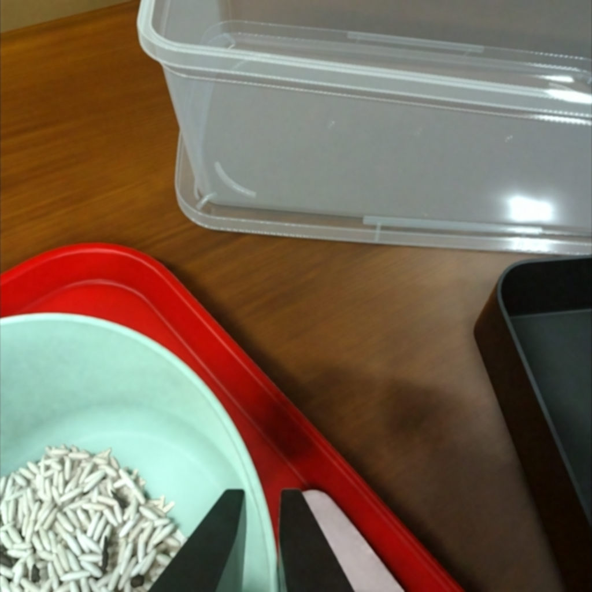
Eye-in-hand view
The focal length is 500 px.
**Looking at this photo, is the surface at 527,359 or the surface at 28,337 farther from where the picture was taken?**
surface at 527,359

**Looking at this photo, is the surface at 195,450 or the surface at 340,415 farther from where the picture was taken?**
surface at 340,415

**Looking at this photo, is the surface at 111,469 or the clear plastic container near 372,232 farther from where the picture was taken?**
clear plastic container near 372,232

**Looking at this photo, is the surface at 195,548 or the surface at 525,343 farther from where the picture was taken?**
surface at 525,343

